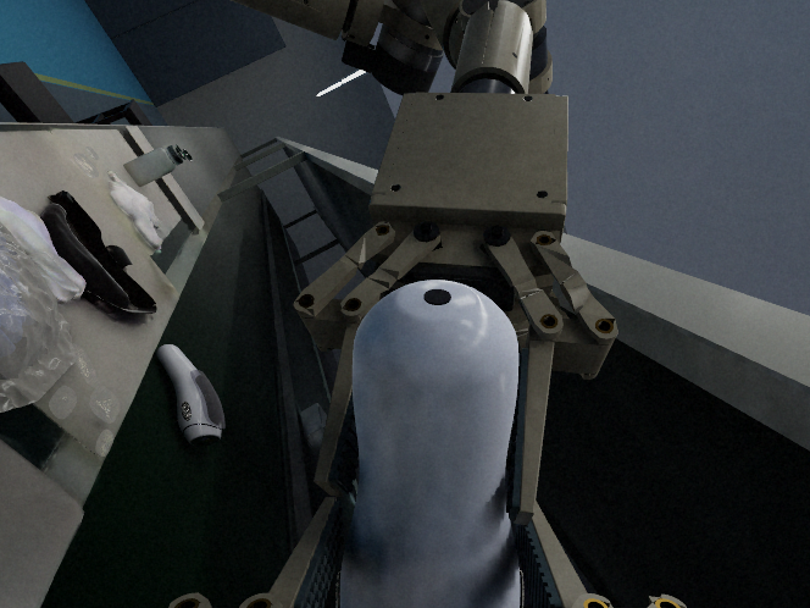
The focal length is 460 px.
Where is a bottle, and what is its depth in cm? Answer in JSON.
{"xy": [165, 161], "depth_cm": 110.4}
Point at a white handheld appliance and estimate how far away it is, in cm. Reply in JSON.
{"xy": [400, 597], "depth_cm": 15.6}
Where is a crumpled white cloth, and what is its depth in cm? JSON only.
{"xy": [142, 215], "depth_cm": 96.4}
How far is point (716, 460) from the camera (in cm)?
33.9
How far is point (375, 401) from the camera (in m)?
0.107
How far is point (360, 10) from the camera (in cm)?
46.6
